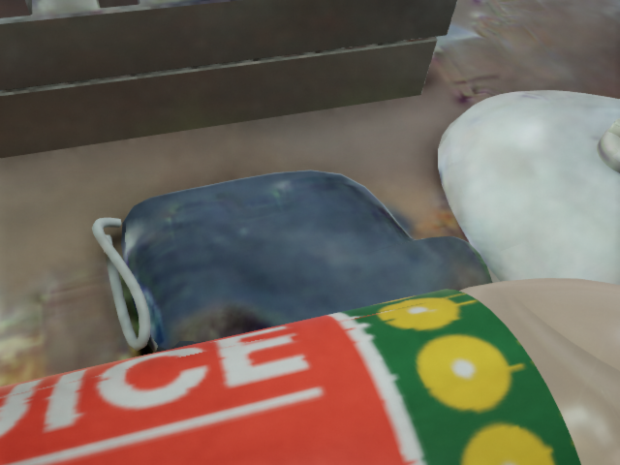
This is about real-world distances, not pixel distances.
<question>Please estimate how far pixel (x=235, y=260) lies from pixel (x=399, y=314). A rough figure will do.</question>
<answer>~9 cm</answer>
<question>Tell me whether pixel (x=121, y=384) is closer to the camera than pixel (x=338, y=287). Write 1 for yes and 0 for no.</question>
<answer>1</answer>
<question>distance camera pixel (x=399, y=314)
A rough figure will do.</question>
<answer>~14 cm</answer>
